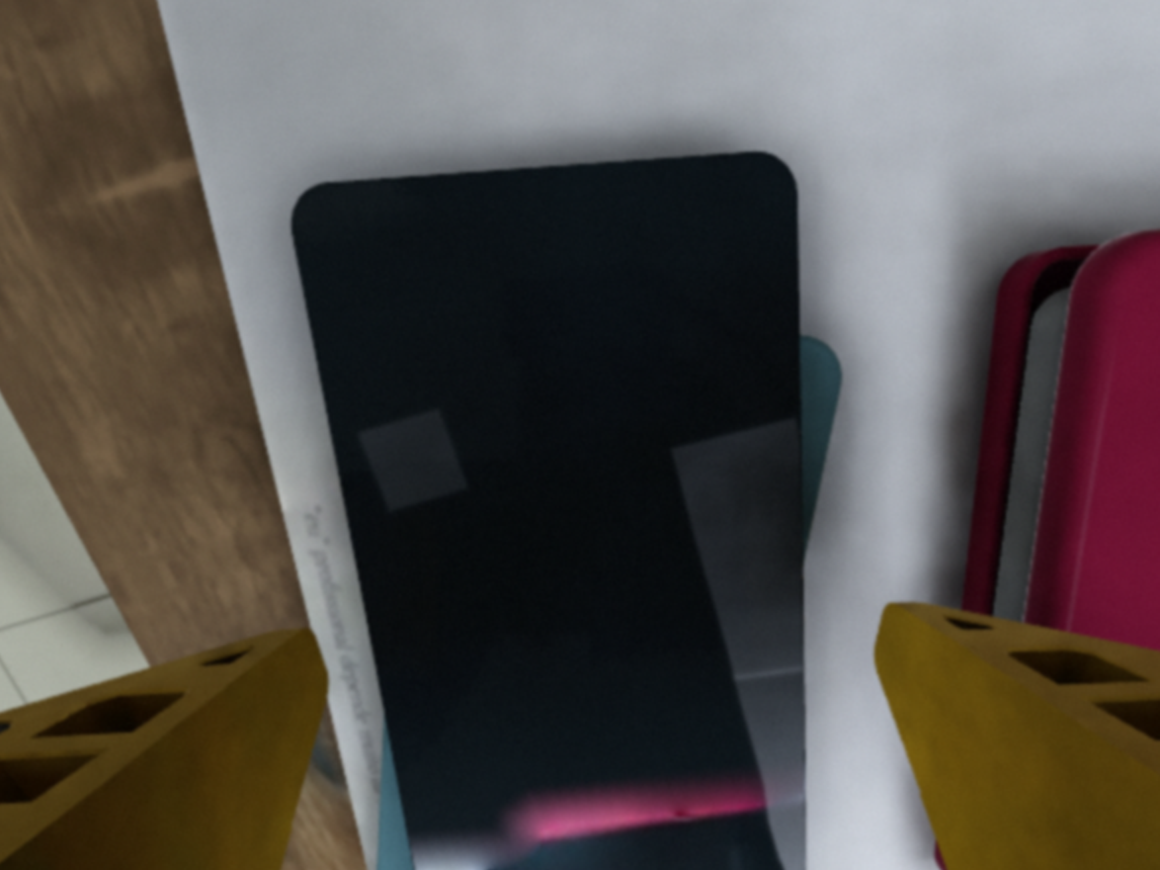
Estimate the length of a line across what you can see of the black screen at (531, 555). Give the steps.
Physical size: about 8.1 cm
Opposite edges: (356, 568), (803, 536)
Apparent size = sqrt((803 - 356)^2 + (568 - 536)^2) = 448 px
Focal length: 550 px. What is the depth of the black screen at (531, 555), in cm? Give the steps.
Depth = focal length * physical size / apparent size = 550 * 8.1 / 448 = 9.9 cm
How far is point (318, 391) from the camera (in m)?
0.11
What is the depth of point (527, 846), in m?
0.11
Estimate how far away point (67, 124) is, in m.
0.11
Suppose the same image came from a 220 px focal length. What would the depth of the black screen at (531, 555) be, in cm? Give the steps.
Depth = focal length * physical size / apparent size = 220 * 8.1 / 448 = 4.0 cm
